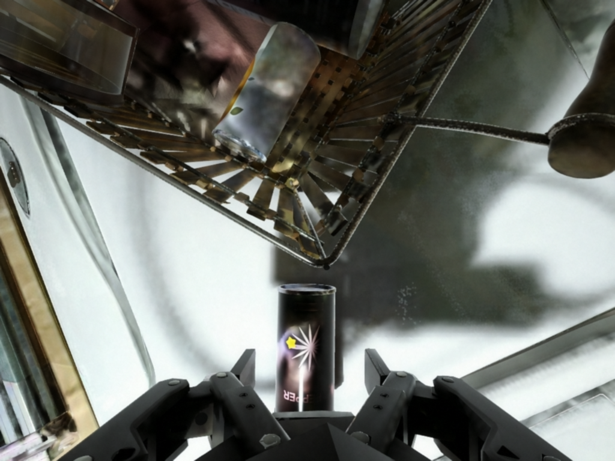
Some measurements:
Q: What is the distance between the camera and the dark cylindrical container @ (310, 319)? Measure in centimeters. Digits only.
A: 18.9
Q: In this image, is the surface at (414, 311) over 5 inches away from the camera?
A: yes
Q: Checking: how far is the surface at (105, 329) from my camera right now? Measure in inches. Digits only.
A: 10.4
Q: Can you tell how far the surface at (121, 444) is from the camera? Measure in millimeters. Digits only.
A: 84
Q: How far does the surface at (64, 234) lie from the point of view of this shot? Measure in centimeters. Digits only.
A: 26.9
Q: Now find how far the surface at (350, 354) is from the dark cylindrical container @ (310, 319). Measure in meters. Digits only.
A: 0.064
